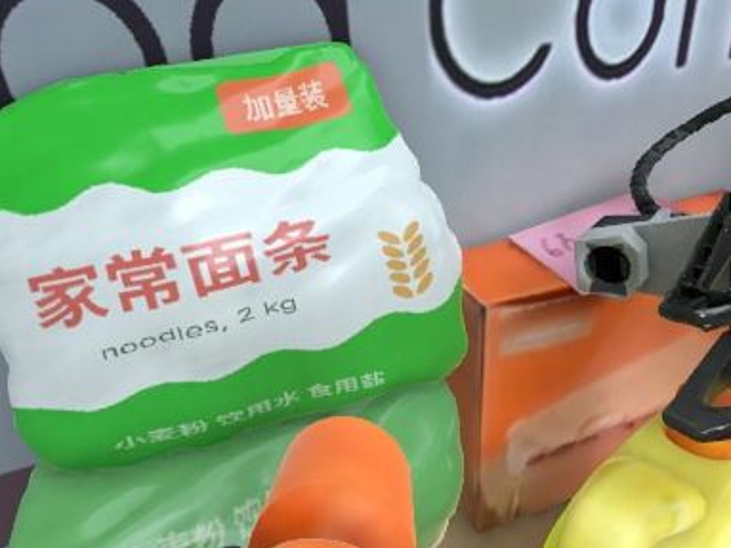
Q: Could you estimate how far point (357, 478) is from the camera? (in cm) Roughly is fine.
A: Approximately 10cm
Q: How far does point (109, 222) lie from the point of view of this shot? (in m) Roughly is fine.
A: Approximately 0.26m
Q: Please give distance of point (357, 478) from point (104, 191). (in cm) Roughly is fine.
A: Approximately 23cm
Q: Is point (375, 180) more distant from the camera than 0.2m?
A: Yes
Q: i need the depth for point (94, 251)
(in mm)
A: Approximately 259mm
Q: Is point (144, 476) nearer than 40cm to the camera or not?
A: Yes
